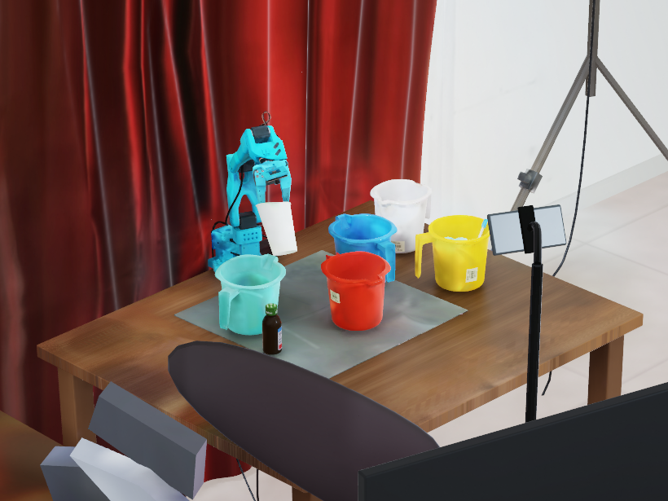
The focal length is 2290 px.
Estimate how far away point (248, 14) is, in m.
4.826
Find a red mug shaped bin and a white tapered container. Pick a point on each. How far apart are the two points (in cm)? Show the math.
Red mug shaped bin: pixel (353, 294), depth ≈ 427.4 cm
White tapered container: pixel (277, 233), depth ≈ 423.2 cm
Gap across the image ≈ 18.0 cm
Depth gap = 427.4 - 423.2 = 4.2 cm
Total distance = sqrt(gap across the image^2 + depth gap^2) = sqrt(18.0^2 + 4.2^2) = 18.5 cm
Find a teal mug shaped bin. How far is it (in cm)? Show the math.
Location: (243, 307)
Edge pixels: (249, 255), (252, 334)
Apparent span = sqrt((252 - 249)^2 + (334 - 255)^2) = 79 px
Actual span ≈ 15.6 cm
Depth = focal length * actual span / apparent span = 2290 * 15.6 / 79 = 452.2 cm
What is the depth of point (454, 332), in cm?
431.8
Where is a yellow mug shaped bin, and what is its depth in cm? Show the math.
Location: (454, 259)
Edge pixels: (450, 290), (453, 215)
Apparent span = sqrt((453 - 450)^2 + (290 - 215)^2) = 75 px
Actual span ≈ 15.4 cm
Depth = focal length * actual span / apparent span = 2290 * 15.4 / 75 = 470.2 cm
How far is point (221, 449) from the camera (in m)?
3.977
